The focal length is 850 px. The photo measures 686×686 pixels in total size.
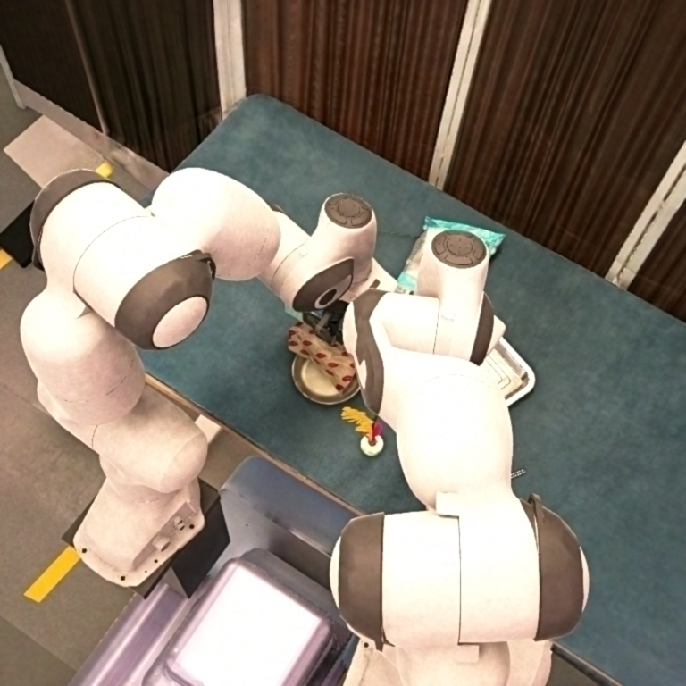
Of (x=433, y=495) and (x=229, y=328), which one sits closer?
(x=433, y=495)

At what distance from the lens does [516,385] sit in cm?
158.4

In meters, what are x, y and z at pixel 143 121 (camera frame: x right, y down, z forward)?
(-0.534, -0.593, 2.277)

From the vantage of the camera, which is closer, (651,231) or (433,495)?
(433,495)

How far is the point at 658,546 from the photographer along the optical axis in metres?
1.45

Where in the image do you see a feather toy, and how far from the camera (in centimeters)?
(373,441), 149.9 centimeters

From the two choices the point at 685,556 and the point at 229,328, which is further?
the point at 229,328

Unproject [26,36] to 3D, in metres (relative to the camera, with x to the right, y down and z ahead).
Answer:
(-0.893, -0.865, 2.401)

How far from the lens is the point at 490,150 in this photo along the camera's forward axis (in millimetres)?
1801

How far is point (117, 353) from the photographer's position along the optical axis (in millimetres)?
920

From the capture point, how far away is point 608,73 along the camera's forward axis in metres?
1.46

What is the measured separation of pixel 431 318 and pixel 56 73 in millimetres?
1844

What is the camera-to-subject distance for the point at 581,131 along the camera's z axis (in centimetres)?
158.7

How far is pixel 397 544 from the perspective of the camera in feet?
2.32

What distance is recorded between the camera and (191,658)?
1.30 m

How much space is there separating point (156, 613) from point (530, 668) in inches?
37.03

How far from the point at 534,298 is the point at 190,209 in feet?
3.15

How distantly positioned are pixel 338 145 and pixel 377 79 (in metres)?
0.16
